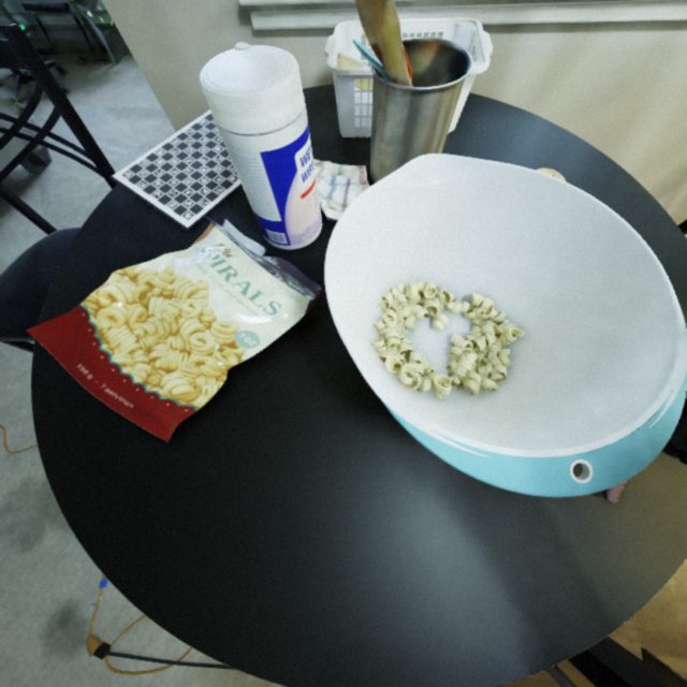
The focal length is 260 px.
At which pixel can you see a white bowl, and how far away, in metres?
(526, 434), 0.198 metres

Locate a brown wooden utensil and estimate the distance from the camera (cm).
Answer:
(377, 32), 29.8 cm

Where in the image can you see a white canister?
(288,173)

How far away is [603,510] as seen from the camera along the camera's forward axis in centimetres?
28.3

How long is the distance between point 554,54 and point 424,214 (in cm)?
70.9

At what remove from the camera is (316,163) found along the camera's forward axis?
490mm

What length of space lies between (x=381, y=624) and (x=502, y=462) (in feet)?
0.76

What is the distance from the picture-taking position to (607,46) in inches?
22.96

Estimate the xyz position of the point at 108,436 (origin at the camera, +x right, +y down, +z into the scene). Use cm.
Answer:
(-30.6, 12.1, 33.5)

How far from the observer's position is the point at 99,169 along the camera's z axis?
2.410 feet

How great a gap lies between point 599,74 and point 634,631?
157.8 centimetres

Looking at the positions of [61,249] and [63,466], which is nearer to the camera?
[63,466]

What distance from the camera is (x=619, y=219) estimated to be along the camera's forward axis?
0.768 ft

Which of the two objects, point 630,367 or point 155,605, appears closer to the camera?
point 630,367

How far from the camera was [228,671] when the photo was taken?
2.601 feet

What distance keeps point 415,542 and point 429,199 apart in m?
0.39

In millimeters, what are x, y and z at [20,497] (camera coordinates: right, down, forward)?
(-1257, 600, 1001)

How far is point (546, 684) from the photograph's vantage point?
758 millimetres

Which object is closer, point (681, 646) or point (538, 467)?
point (538, 467)

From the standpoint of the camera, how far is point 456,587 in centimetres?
26.3
